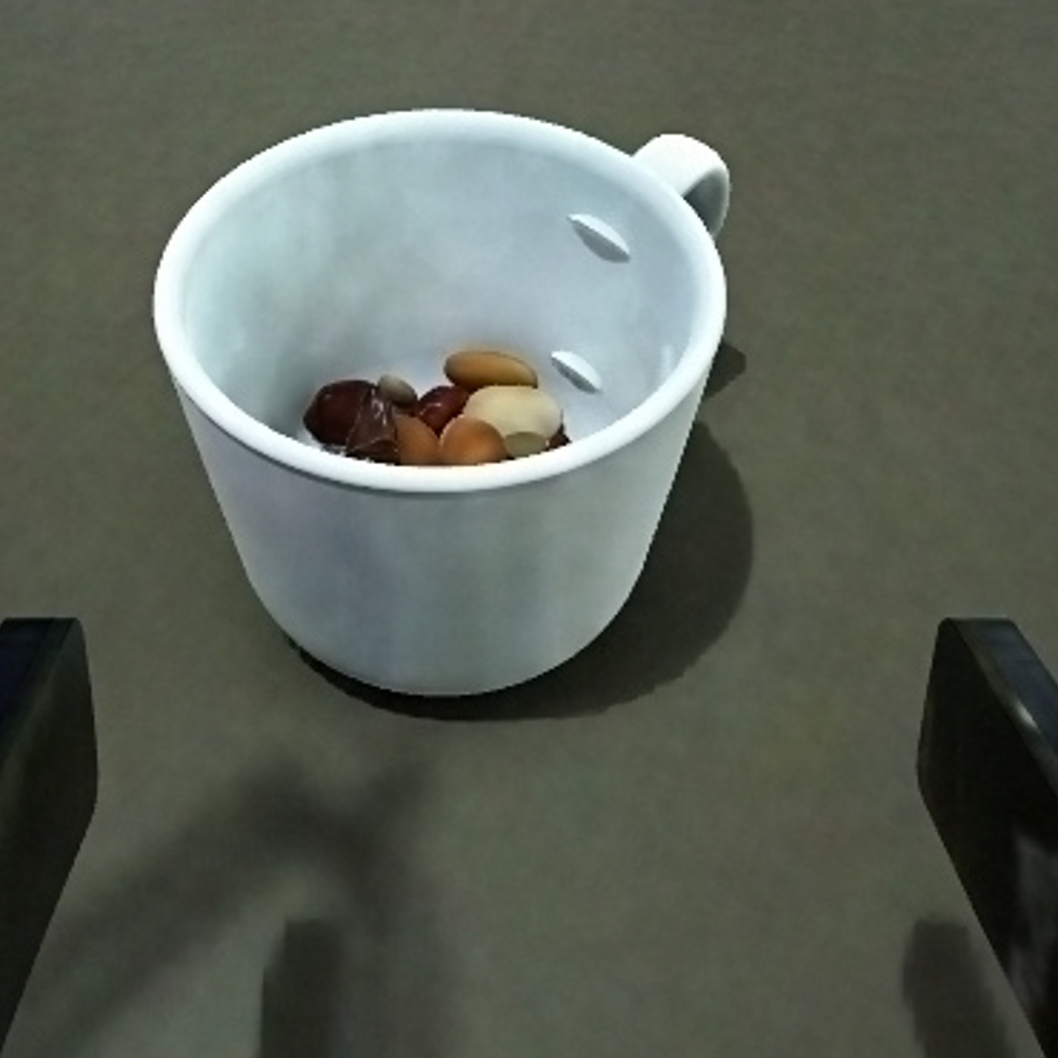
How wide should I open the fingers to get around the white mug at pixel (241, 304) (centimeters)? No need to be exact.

7 centimeters

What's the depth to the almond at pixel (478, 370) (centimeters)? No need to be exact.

25 centimeters

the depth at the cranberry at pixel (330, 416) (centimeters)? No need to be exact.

25 centimeters

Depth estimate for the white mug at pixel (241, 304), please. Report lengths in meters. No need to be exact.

0.22 meters

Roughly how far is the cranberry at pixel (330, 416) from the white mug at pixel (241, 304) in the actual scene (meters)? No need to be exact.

0.03 meters

